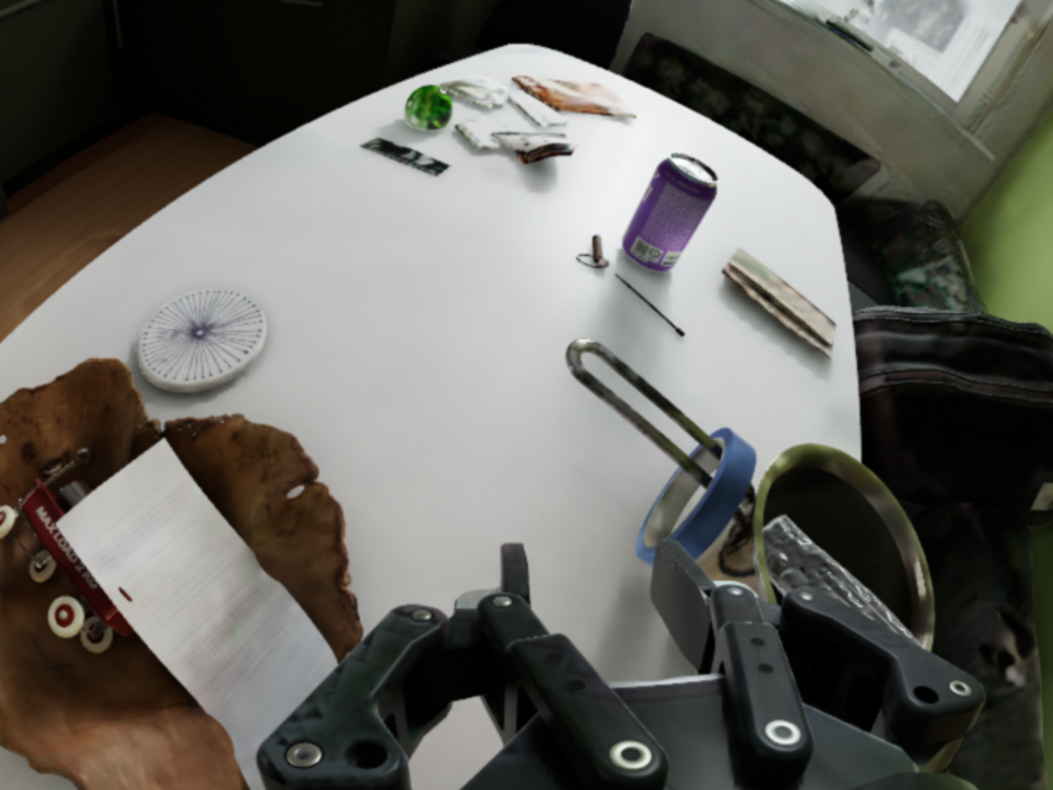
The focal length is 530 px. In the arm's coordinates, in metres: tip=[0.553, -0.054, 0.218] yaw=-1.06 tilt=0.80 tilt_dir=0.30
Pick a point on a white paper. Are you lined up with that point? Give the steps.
White paper: pixel (258, 651)
Where the gripper would land if it went straight down: (485, 653)
Error right in the picture ≈ -0.123 m
Error up in the picture ≈ -0.016 m
Picture right, in the arm's axes = (cos(yaw), sin(yaw)) = (cos(-1.06), sin(-1.06)) = (0.489, -0.872)
Picture up, in the arm's axes = (-sin(yaw), cos(yaw)) = (0.872, 0.489)
Move = error right × picture right + error up × picture up = -0.123 × (0.489, -0.872) + (-0.016) × (0.872, 0.489) = (-0.074, 0.099) m
New position = tip + move = (0.553, -0.054) + (-0.074, 0.099) = (0.479, 0.045) m
Length of the move = √((-0.074)² + 0.099²) = 0.124 m
Lined up (within 0.02 m)? 0.124 ≥ 0.02, so no
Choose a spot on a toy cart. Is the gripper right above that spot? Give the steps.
Toy cart: pixel (41, 514)
Where the gripper would land if it went straight down: (485, 653)
Error right in the picture ≈ -0.256 m
Error up in the picture ≈ 0.031 m
Picture right, in the arm's axes = (cos(yaw), sin(yaw)) = (cos(-1.06), sin(-1.06)) = (0.489, -0.872)
Picture up, in the arm's axes = (-sin(yaw), cos(yaw)) = (0.872, 0.489)
Move = error right × picture right + error up × picture up = -0.256 × (0.489, -0.872) + 0.031 × (0.872, 0.489) = (-0.098, 0.238) m
New position = tip + move = (0.553, -0.054) + (-0.098, 0.238) = (0.455, 0.184) m
Length of the move = √((-0.098)² + 0.238²) = 0.257 m
Lined up (within 0.02 m)? 0.257 ≥ 0.02, so no
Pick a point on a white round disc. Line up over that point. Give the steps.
White round disc: pixel (189, 343)
Where the gripper would land if it went straight down: (485, 653)
Error right in the picture ≈ -0.228 m
Error up in the picture ≈ 0.200 m
Picture right, in the arm's axes = (cos(yaw), sin(yaw)) = (cos(-1.06), sin(-1.06)) = (0.489, -0.872)
Picture up, in the arm's axes = (-sin(yaw), cos(yaw)) = (0.872, 0.489)
Move = error right × picture right + error up × picture up = -0.228 × (0.489, -0.872) + 0.200 × (0.872, 0.489) = (0.063, 0.297) m
New position = tip + move = (0.553, -0.054) + (0.063, 0.297) = (0.616, 0.243) m
Length of the move = √(0.063² + 0.297²) = 0.304 m
Already lined up (within 0.02 m)? 0.304 ≥ 0.02, so no
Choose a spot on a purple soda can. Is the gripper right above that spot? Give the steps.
Purple soda can: pixel (682, 193)
Where the gripper would land if it went straight down: (485, 653)
Error right in the picture ≈ 0.167 m
Error up in the picture ≈ 0.389 m
Picture right, in the arm's axes = (cos(yaw), sin(yaw)) = (cos(-1.06), sin(-1.06)) = (0.489, -0.872)
Picture up, in the arm's axes = (-sin(yaw), cos(yaw)) = (0.872, 0.489)
Move = error right × picture right + error up × picture up = 0.167 × (0.489, -0.872) + 0.389 × (0.872, 0.489) = (0.421, 0.045) m
New position = tip + move = (0.553, -0.054) + (0.421, 0.045) = (0.974, -0.009) m
Length of the move = √(0.421² + 0.045²) = 0.423 m
Lined up (within 0.02 m)? 0.423 ≥ 0.02, so no
